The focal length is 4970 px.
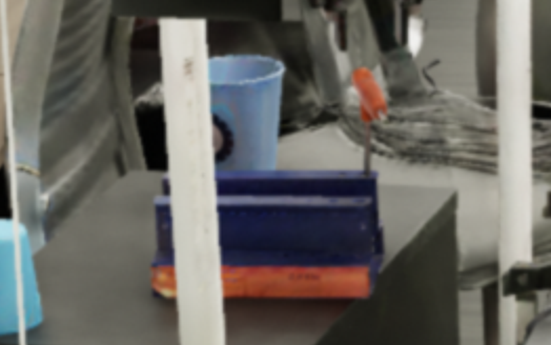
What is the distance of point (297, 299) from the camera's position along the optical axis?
14.000ft

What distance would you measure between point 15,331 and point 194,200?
61.2 centimetres

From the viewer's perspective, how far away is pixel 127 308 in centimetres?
426.3

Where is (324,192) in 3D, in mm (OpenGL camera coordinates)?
(43, -17, -4324)

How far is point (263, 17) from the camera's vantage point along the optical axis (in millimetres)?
3289

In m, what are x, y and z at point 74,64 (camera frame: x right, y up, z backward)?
(-0.232, 0.125, -5.762)

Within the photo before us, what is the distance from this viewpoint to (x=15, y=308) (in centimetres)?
420.6

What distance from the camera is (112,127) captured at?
5.945 metres

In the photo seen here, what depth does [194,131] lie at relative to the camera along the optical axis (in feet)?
11.846

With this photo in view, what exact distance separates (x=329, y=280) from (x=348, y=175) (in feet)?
0.376

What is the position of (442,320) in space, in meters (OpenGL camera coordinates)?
(0.153, -0.136, -4.541)

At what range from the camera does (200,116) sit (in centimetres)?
361.0

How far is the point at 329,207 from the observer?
4279 mm

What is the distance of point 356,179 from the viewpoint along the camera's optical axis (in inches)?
169.97
